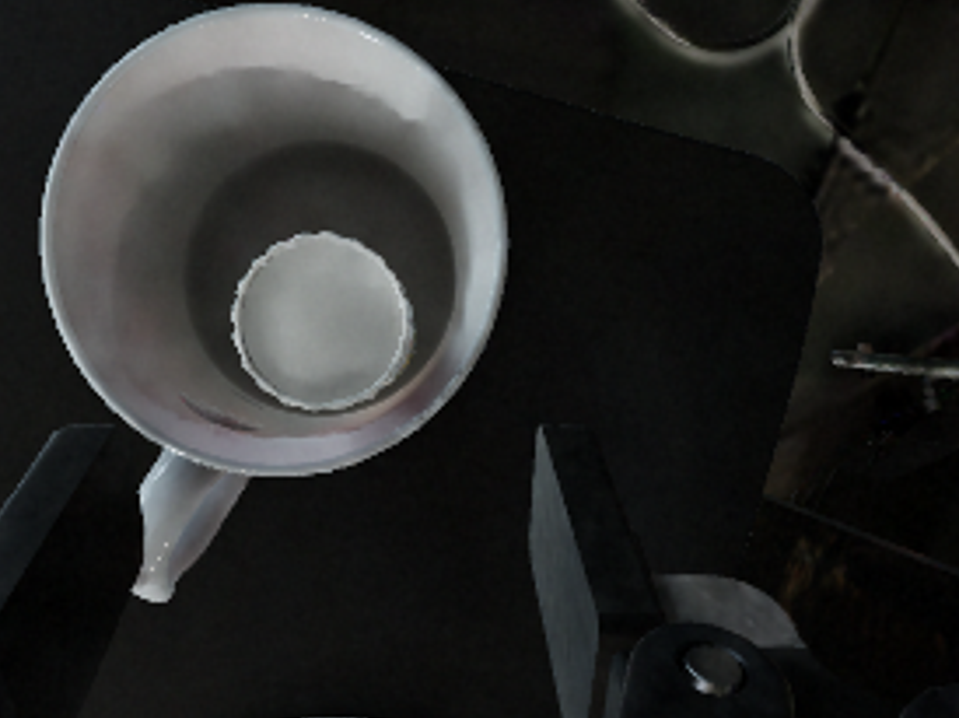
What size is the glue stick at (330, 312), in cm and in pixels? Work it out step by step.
Physical span ≈ 2.9 cm
Opposite edges: (259, 384), (384, 259)
Apparent span = √((384 − 259)² + (384 − 259)²) = 177 px
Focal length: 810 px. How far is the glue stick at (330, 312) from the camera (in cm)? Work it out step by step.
Distance = focal length × physical span / apparent span = 810 × 2.9 / 177 = 13.3 cm
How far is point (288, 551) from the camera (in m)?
0.263
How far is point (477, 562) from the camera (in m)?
0.263
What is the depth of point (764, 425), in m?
0.260
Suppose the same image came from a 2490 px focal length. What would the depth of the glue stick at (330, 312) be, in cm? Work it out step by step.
Distance = focal length × physical span / apparent span = 2490 × 2.9 / 177 = 40.8 cm
